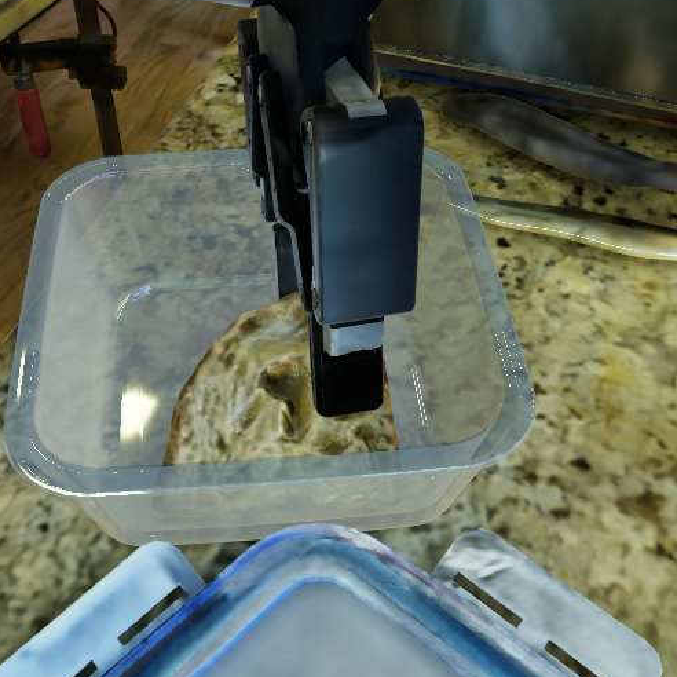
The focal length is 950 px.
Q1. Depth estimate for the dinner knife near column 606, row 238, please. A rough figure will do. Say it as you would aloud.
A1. forty-three centimetres

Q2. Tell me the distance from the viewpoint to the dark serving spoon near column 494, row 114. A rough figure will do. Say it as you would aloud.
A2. forty-eight centimetres

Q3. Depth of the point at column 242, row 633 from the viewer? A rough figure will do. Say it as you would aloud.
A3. thirty centimetres

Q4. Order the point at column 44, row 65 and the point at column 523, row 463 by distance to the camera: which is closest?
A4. the point at column 523, row 463

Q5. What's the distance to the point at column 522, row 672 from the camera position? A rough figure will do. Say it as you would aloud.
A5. twenty-nine centimetres

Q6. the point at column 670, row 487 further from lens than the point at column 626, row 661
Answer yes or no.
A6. yes

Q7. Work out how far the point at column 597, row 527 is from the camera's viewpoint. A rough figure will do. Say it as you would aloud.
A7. thirty-four centimetres

